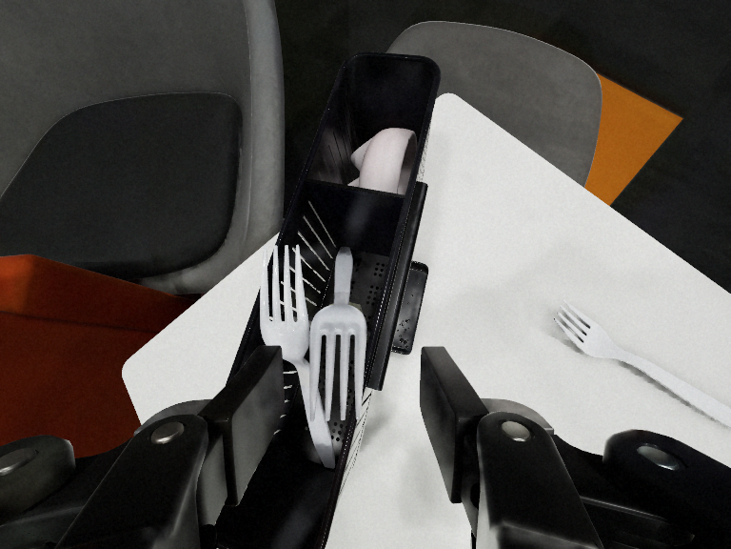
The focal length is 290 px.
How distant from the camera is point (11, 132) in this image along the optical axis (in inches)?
25.38

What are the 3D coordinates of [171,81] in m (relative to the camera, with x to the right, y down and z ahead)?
(-0.464, -0.461, 0.703)

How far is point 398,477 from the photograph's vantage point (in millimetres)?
215

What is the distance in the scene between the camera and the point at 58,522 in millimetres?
41

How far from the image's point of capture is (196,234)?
533mm

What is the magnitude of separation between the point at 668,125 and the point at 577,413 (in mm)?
1351

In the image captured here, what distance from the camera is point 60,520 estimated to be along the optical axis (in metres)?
0.04

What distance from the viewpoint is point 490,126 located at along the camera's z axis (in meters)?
0.29

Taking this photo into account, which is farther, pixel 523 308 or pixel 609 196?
pixel 609 196

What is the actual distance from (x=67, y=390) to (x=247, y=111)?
1.874ft

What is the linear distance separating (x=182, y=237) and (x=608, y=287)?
619 mm

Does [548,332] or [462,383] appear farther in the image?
[548,332]

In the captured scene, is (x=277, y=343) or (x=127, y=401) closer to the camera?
(x=277, y=343)

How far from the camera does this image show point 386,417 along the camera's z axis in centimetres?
22.6

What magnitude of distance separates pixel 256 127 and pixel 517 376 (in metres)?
0.50

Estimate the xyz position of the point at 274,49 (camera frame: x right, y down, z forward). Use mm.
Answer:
(-153, -380, 496)

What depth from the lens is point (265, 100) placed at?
48.0 centimetres

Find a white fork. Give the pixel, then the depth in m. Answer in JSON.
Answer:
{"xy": [339, 314], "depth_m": 0.138}
